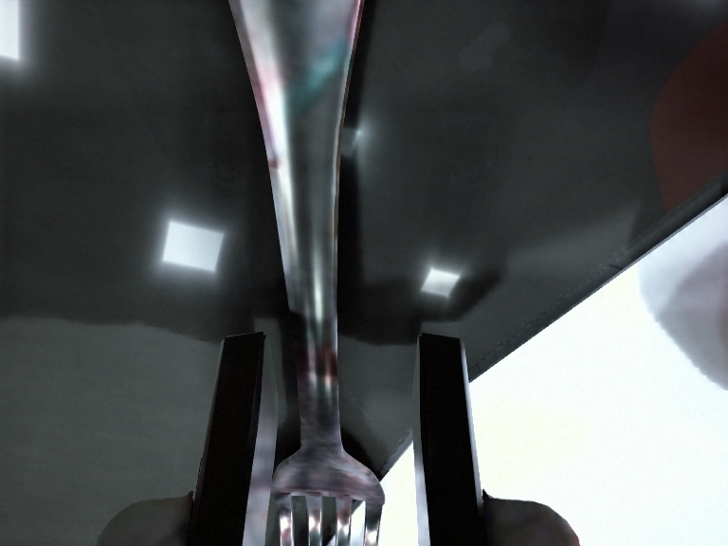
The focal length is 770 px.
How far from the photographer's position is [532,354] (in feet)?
0.449

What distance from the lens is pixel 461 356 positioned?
11.3 cm

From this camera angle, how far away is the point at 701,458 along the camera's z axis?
0.530 feet

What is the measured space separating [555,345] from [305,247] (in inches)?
2.00

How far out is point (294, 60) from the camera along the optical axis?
0.303ft

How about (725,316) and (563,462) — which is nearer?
(725,316)

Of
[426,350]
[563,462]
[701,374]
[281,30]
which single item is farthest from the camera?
[563,462]

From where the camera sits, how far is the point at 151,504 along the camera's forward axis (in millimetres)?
100

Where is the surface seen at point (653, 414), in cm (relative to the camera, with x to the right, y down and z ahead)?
(5.6, 2.8, 15.0)

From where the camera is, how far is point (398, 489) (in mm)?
172

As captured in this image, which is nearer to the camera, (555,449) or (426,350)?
(426,350)

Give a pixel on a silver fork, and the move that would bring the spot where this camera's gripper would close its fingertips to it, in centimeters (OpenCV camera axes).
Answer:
(320, 39), offset (-0.2, -4.3, -3.4)

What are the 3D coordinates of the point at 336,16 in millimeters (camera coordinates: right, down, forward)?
(-3, -29, 88)

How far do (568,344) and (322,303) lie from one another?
1.80 inches

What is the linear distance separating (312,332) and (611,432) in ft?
0.230

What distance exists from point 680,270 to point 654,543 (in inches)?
3.93

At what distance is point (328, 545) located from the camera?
193 mm

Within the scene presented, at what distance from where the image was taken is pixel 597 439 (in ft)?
0.514
